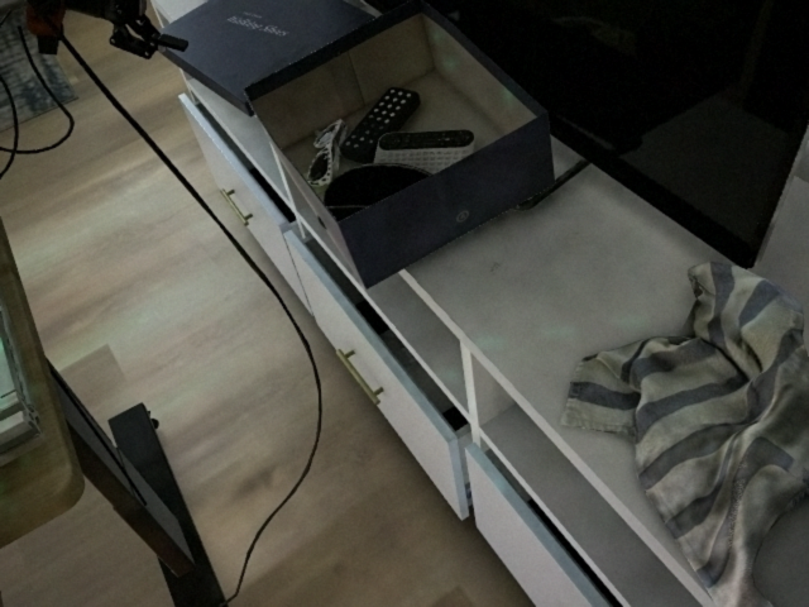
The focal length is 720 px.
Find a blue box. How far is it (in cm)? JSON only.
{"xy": [523, 151], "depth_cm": 81.2}
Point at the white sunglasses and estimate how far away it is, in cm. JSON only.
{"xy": [321, 161], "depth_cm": 97.0}
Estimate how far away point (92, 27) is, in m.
2.622
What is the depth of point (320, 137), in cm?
101.2
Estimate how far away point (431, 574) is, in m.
1.215
